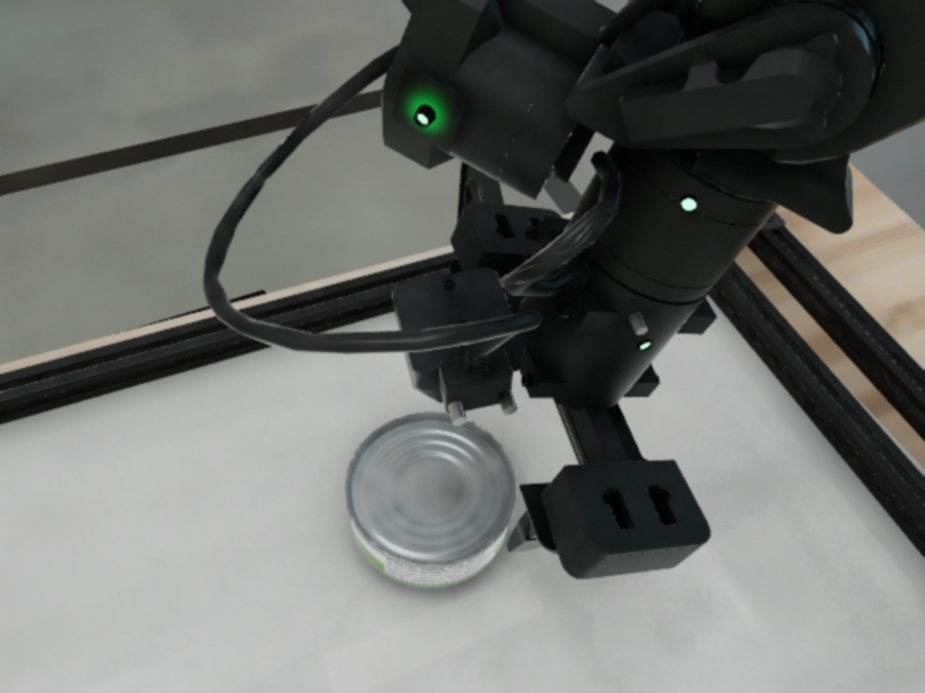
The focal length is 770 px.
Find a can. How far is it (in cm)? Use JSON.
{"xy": [424, 491], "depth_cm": 38.6}
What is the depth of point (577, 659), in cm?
36.9
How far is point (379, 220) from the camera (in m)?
1.710
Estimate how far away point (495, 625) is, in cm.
37.6
